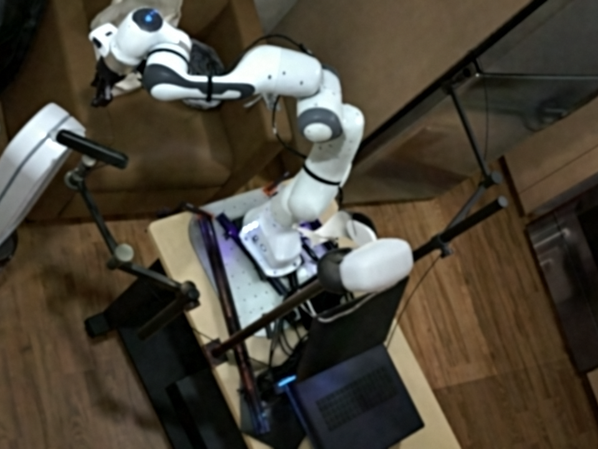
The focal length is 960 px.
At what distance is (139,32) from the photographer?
2.168 meters

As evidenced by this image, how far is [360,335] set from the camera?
9.014ft

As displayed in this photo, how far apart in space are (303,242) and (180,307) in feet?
2.148

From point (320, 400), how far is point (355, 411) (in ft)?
0.385

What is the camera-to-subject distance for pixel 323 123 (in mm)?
2306

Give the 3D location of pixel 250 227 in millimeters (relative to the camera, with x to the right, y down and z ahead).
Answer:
(-145, 8, 2834)

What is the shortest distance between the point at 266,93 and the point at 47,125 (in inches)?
40.60

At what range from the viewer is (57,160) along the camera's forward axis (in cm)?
267.3

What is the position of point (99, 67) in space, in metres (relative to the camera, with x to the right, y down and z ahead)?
(-0.482, -0.381, 2.320)

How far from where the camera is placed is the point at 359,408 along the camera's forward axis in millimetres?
2746

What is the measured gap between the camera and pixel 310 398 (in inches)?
105.30

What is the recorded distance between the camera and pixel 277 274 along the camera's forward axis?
2863 millimetres

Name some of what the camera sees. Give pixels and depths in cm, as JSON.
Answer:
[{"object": "white tower fan", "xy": [8, 194], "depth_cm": 254.6}, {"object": "laptop stand", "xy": [281, 388], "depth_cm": 271.1}]

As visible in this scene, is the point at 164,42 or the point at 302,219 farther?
the point at 302,219

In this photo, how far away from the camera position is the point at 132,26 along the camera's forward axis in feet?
7.118

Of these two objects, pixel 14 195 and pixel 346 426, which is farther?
pixel 346 426

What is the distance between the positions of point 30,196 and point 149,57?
30.60 inches

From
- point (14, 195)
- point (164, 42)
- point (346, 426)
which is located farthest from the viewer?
point (346, 426)
